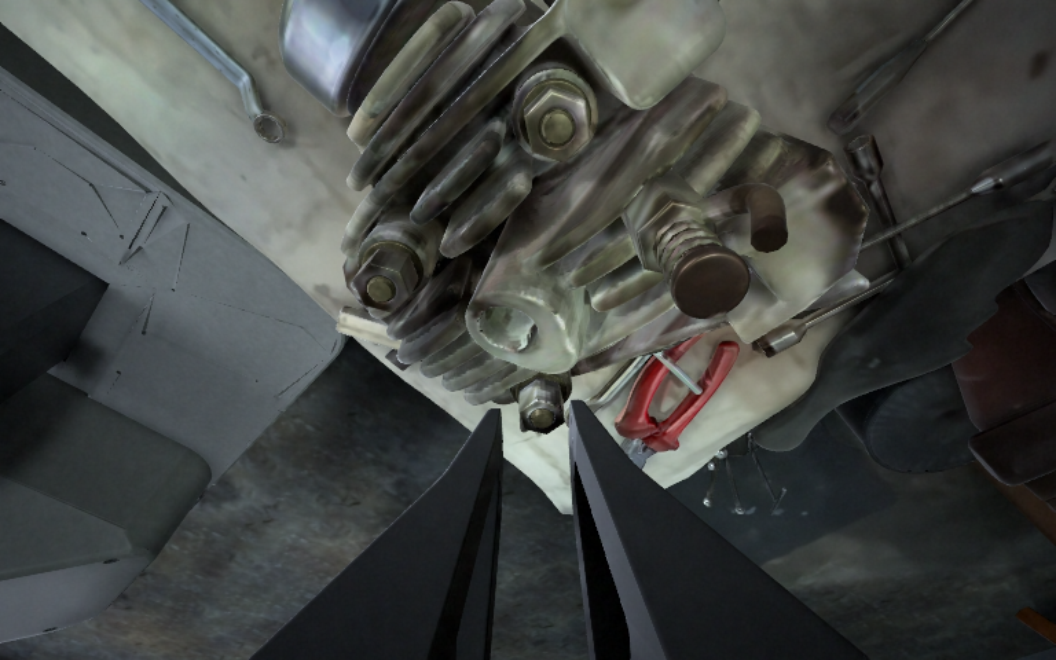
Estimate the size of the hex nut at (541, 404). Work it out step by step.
Physical span ~ 1.4 cm
Edge pixels: (541, 378), (541, 433)
Span in the image = 433 - 378 = 55 px
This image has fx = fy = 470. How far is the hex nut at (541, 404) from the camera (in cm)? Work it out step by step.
Depth = focal length * physical span / span in the image = 470 * 1.4 / 55 = 12.0 cm
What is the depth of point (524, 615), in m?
1.216
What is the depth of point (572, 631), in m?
1.262
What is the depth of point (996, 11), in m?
0.258
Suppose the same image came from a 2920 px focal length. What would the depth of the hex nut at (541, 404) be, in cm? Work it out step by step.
Depth = focal length * physical span / span in the image = 2920 * 1.4 / 55 = 74.3 cm
